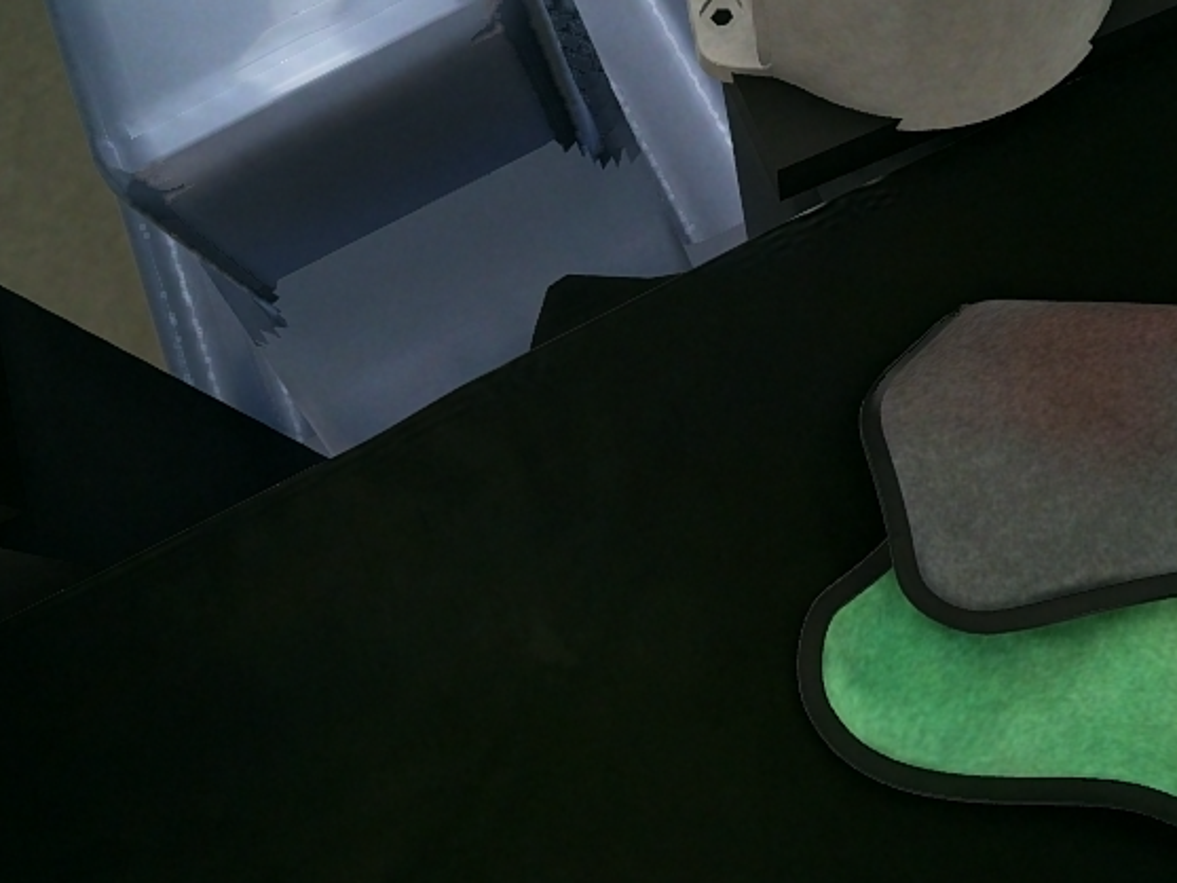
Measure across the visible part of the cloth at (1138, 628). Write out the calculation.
Actual size ~ 16.3 cm
Edge pixels: (1132, 811), (1151, 304)
Size in the image = sqrt((1151 - 1132)**2 + (811 - 304)**2) = 507 px
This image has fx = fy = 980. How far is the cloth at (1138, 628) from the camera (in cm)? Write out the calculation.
Depth = focal length * actual size / size in the image = 980 * 16.3 / 507 = 31.5 cm
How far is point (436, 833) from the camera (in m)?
0.339
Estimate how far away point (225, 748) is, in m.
0.359
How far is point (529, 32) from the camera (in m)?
0.430
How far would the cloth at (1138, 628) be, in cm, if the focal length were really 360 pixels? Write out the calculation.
Depth = focal length * actual size / size in the image = 360 * 16.3 / 507 = 11.6 cm
